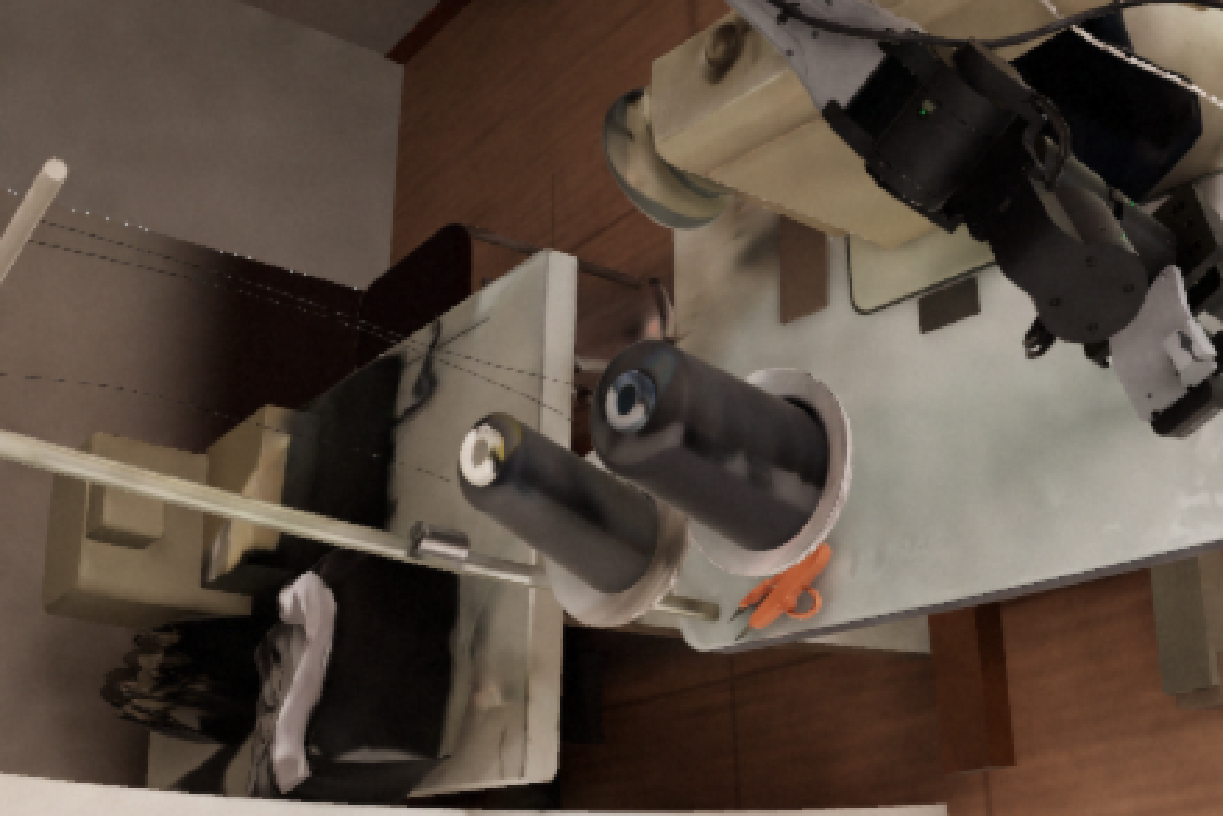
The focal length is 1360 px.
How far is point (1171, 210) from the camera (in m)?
0.725
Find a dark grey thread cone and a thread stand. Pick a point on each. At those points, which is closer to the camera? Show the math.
Dark grey thread cone: pixel (683, 413), depth ~ 71.2 cm
Thread stand: pixel (839, 438), depth ~ 79.2 cm
Compare the depths: 71.2 < 79.2
Closer to the camera: dark grey thread cone
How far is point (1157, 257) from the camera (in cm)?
69.9
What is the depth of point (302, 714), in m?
1.319
